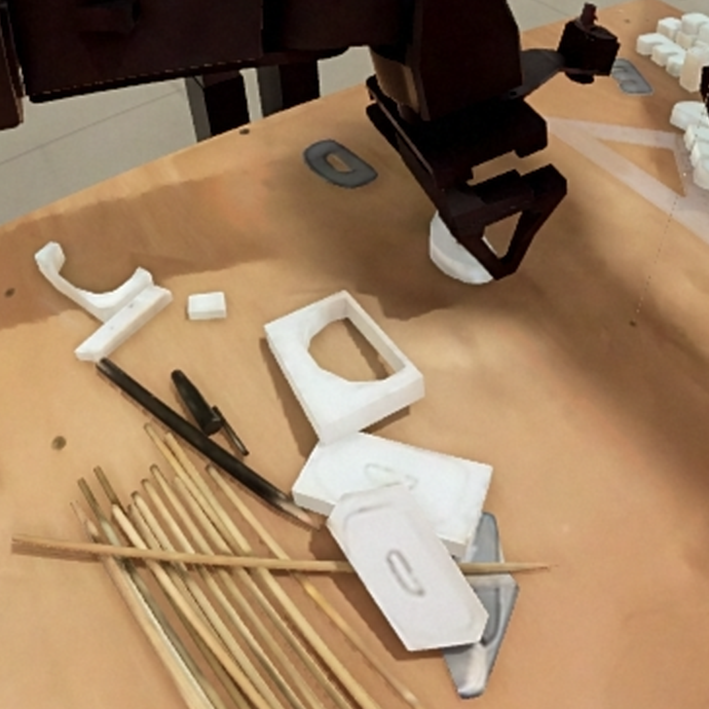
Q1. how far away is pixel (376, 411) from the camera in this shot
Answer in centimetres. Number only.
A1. 35.1

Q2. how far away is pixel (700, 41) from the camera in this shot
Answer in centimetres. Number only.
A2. 61.5

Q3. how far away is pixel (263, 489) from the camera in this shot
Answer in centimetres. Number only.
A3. 34.1

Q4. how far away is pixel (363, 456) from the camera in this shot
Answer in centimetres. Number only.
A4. 34.4

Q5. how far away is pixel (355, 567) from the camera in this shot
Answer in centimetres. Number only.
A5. 30.0

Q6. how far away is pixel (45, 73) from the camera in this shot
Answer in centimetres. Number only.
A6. 24.5

